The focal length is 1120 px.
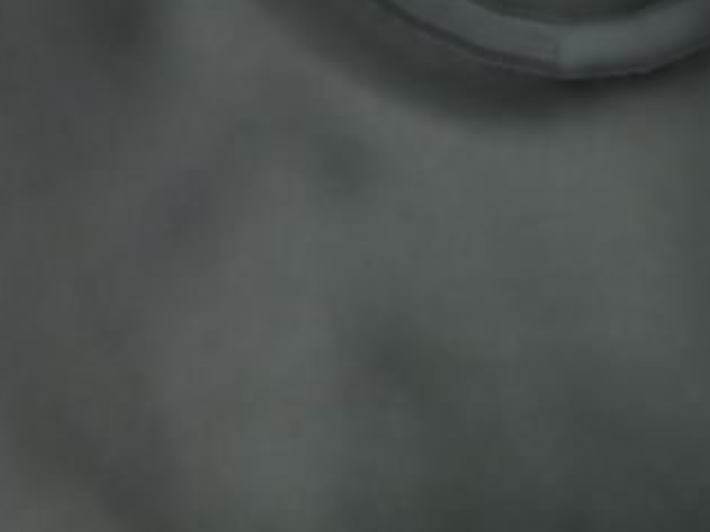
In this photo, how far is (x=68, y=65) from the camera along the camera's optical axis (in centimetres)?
13.6

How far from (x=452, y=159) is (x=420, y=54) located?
14mm

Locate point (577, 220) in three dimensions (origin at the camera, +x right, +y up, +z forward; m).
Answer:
(0.026, 0.005, 0.136)

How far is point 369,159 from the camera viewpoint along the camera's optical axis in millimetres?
136

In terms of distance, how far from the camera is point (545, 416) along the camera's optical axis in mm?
129

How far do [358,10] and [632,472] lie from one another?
0.064 meters

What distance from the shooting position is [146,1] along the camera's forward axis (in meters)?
0.139

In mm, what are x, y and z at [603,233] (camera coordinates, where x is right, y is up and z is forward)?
(29, 4, 135)

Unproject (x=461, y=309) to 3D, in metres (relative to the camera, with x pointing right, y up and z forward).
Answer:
(0.012, -0.005, 0.132)

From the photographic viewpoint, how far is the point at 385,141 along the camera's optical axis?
0.137 metres

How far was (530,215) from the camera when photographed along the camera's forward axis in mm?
135

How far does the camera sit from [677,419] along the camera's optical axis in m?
0.130

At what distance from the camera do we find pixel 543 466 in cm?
12.8

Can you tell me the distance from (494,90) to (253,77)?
0.096ft

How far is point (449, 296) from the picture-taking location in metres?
0.132
